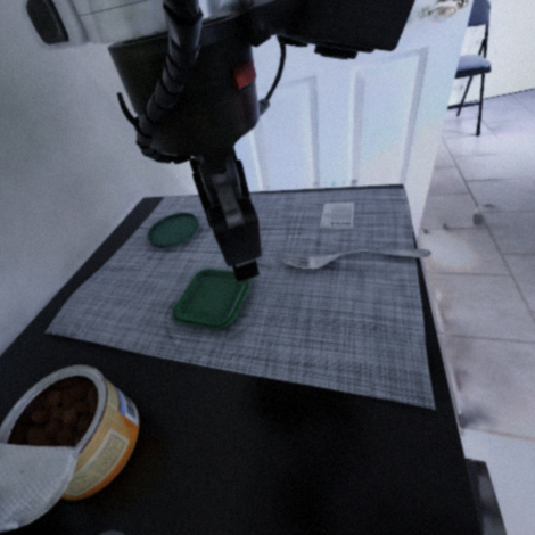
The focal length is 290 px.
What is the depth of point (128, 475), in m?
0.242
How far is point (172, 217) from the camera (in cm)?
52.6
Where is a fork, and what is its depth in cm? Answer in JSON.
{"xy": [315, 261], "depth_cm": 37.3}
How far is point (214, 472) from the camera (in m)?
0.231
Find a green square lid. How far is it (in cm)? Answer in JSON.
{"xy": [214, 294], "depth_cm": 36.5}
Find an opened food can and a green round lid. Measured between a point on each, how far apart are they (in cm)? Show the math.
Opened food can: at (0, 464), depth ≈ 19.6 cm
Green round lid: at (162, 235), depth ≈ 49.0 cm
Offset in the image plane ≈ 18.2 cm
Depth offset = 49.0 - 19.6 = 29.4 cm
Distance = sqrt(offset in the image plane^2 + depth offset^2) = sqrt(18.2^2 + 29.4^2) = 34.6 cm
